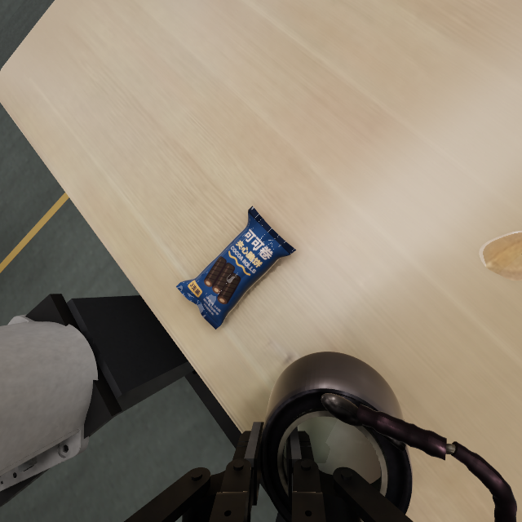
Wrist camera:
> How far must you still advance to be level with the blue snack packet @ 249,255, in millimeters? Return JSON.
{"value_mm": 79}
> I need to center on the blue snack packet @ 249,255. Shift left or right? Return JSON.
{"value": "left"}
